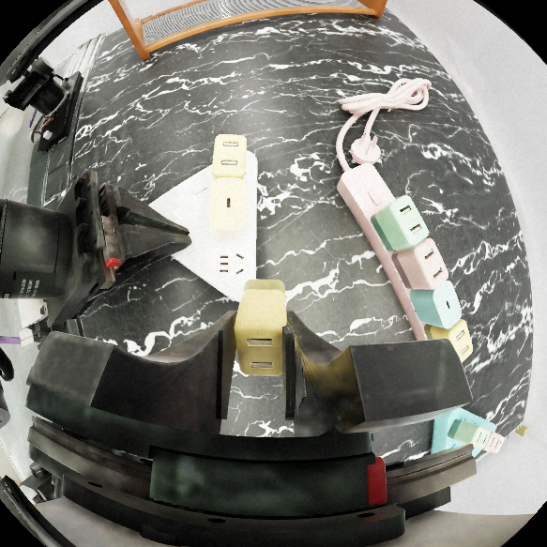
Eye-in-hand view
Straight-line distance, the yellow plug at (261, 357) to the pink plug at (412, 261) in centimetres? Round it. Approx. 15 cm
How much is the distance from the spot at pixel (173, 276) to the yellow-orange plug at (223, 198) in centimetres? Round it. Approx. 12 cm
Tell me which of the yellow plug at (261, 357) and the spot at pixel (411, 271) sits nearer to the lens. The yellow plug at (261, 357)
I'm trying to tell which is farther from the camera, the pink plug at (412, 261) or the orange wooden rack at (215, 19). The orange wooden rack
